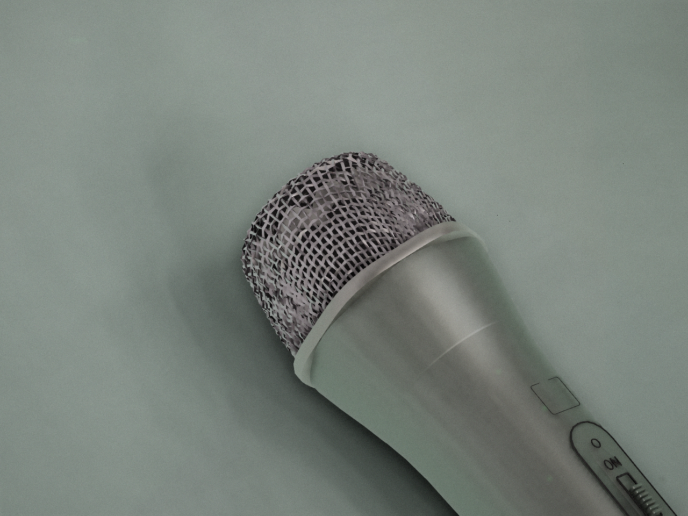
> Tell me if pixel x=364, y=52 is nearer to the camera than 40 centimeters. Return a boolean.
false
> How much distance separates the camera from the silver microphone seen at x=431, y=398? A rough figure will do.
46 centimeters
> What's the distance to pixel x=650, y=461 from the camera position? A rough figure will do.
50 centimeters
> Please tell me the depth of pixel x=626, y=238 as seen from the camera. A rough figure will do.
53 centimeters
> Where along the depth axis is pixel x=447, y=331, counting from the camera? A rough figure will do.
46 centimeters
